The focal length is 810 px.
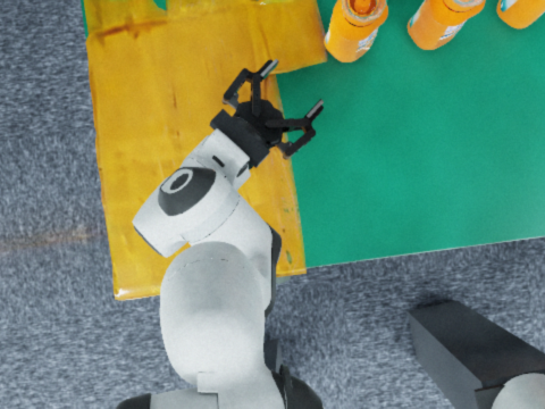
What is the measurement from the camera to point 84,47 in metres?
2.233

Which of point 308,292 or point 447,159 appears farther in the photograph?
point 308,292

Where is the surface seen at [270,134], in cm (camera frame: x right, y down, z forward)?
(-0.3, -10.4, 121.7)

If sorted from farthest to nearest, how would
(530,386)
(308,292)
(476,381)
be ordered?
(308,292)
(476,381)
(530,386)

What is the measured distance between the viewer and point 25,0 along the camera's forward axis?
2236mm

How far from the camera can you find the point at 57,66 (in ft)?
7.333

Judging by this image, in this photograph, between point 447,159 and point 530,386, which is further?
point 447,159

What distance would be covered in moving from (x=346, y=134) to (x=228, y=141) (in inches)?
14.27

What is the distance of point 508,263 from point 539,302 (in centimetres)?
13.9

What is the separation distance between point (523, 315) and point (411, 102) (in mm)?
1020

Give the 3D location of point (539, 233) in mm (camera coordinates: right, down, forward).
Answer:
(469, 51, 1426)

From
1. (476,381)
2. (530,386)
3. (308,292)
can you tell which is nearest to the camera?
(530,386)

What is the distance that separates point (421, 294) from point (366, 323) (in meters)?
0.170

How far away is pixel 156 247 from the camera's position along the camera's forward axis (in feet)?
3.736

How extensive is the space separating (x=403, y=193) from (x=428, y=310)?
2.641ft

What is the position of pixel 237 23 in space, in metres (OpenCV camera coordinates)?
(-0.061, -0.318, 1.431)

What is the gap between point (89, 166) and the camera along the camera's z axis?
2.235 m

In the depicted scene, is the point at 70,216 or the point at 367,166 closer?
the point at 367,166

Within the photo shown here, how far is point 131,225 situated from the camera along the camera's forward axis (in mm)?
1438

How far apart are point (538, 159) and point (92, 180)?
1.256 metres

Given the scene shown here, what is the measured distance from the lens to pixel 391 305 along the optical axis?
222.1 centimetres

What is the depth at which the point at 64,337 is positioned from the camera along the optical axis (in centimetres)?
224.0

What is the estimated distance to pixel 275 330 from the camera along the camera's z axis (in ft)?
7.309
